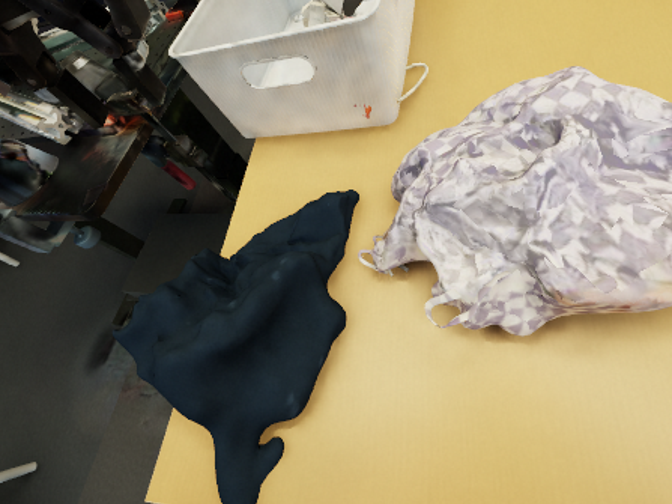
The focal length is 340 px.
Report the depth value at the dark blue shirt at (254, 339).
Answer: Looks like 13.0 inches.
Report the depth value at the purple patterned cloth at (600, 214).
Answer: Looks like 9.2 inches.
Report the depth value at the cream cloth at (337, 0).
Answer: Looks like 19.6 inches.
Report the depth value at the point at (599, 157).
Answer: Looks like 9.7 inches.
Report the depth value at the point at (301, 149).
Answer: Looks like 20.7 inches.
Report the depth value at the point at (292, 464).
Answer: Looks like 13.1 inches.
Looking at this photo, what's the depth of the point at (382, 324)?
Answer: It's roughly 14.1 inches from the lens.
